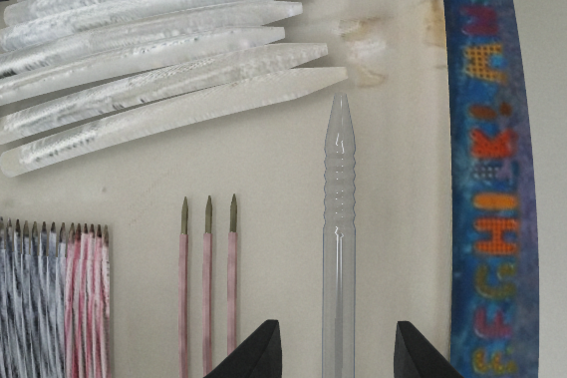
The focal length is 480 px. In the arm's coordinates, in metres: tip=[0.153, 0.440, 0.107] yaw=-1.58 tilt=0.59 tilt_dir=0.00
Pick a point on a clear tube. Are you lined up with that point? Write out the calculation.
Clear tube: at (339, 289)
Where the gripper would land: (339, 331)
Offset right in the picture ~ 0.000 m
Offset up in the picture ~ 0.012 m
Picture right, in the arm's axes = (cos(yaw), sin(yaw)) = (cos(-1.58), sin(-1.58)) = (-0.009, -1.000)
Picture up, in the arm's axes = (-sin(yaw), cos(yaw)) = (1.000, -0.009)
Move = offset right * picture right + offset up * picture up = 0.000 * (-0.009, -1.000) + 0.012 * (1.000, -0.009) = (0.012, 0.000) m
New position = tip + move = (0.153, 0.440) + (0.012, 0.000) = (0.165, 0.440) m
Distance to move = sqrt(0.012**2 + 0.000**2) = 0.012 m
Lined up (within 0.02 m)? 0.012 < 0.02, so yes
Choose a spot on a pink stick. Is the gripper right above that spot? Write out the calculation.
Pink stick: at (207, 297)
Where the gripper would land: (339, 331)
Offset right in the picture ~ -0.040 m
Offset up in the picture ~ 0.009 m
Picture right, in the arm's axes = (cos(yaw), sin(yaw)) = (cos(-1.58), sin(-1.58)) = (-0.009, -1.000)
Picture up, in the arm's axes = (-sin(yaw), cos(yaw)) = (1.000, -0.009)
Move = offset right * picture right + offset up * picture up = -0.040 * (-0.009, -1.000) + 0.009 * (1.000, -0.009) = (0.009, 0.040) m
New position = tip + move = (0.153, 0.440) + (0.009, 0.040) = (0.162, 0.480) m
Distance to move = sqrt(0.009**2 + 0.040**2) = 0.041 m
Lined up (within 0.02 m)? 0.041 >= 0.02, so no
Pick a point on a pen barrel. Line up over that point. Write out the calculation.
Pen barrel: at (141, 118)
Where the gripper would land: (339, 331)
Offset right in the picture ~ -0.063 m
Offset up in the picture ~ 0.063 m
Picture right, in the arm's axes = (cos(yaw), sin(yaw)) = (cos(-1.58), sin(-1.58)) = (-0.009, -1.000)
Picture up, in the arm's axes = (-sin(yaw), cos(yaw)) = (1.000, -0.009)
Move = offset right * picture right + offset up * picture up = -0.063 * (-0.009, -1.000) + 0.063 * (1.000, -0.009) = (0.064, 0.062) m
New position = tip + move = (0.153, 0.440) + (0.064, 0.062) = (0.217, 0.502) m
Distance to move = sqrt(0.064**2 + 0.062**2) = 0.089 m
Already lined up (within 0.02 m)? 0.089 >= 0.02, so no
